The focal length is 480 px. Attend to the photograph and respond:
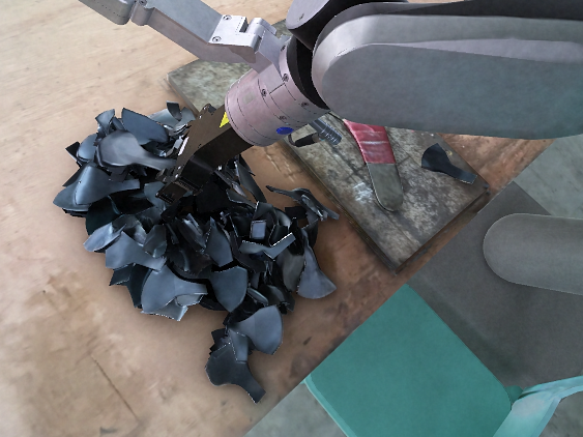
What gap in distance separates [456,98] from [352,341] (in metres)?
0.860

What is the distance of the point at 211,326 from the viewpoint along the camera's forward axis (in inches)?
22.15

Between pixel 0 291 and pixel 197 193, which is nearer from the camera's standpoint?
pixel 197 193

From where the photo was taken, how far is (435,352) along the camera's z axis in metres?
1.079

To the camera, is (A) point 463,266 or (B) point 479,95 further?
(A) point 463,266

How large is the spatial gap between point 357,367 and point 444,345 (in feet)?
0.710

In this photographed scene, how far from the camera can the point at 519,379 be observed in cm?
117.8

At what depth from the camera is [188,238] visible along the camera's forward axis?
21.15 inches

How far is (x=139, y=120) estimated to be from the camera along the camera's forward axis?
573mm

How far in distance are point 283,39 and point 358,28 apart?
0.102 meters

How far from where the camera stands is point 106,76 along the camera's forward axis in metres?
0.674

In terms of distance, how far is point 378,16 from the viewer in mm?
230

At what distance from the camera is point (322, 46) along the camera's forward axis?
243 millimetres

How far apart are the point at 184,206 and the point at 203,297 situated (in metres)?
0.124

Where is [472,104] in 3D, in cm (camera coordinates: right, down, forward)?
(9.4, -6.0, 25.2)

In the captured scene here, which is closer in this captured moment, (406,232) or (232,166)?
(232,166)

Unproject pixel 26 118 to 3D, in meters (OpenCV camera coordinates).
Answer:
(-0.353, -0.133, 0.617)

